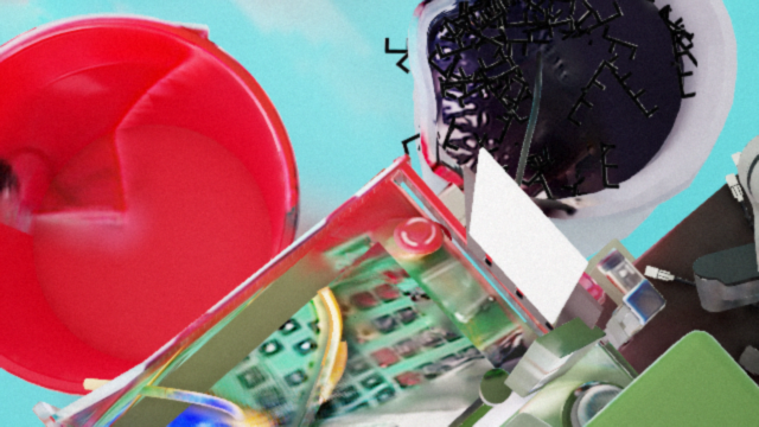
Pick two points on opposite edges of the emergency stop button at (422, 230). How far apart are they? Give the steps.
True span ≈ 3.3 cm
Edge pixels: (422, 217), (422, 255)
Span in pixels = 255 − 217 = 38 px
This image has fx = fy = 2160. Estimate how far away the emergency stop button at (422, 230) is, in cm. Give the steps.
Distance from the camera = focal length × true span ÷ span in pixels = 2160 × 3.3 ÷ 38 = 187.6 cm
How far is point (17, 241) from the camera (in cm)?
265.4
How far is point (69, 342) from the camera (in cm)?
263.4
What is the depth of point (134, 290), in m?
2.705
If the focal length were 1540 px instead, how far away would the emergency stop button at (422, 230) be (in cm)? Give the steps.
Distance from the camera = focal length × true span ÷ span in pixels = 1540 × 3.3 ÷ 38 = 133.7 cm
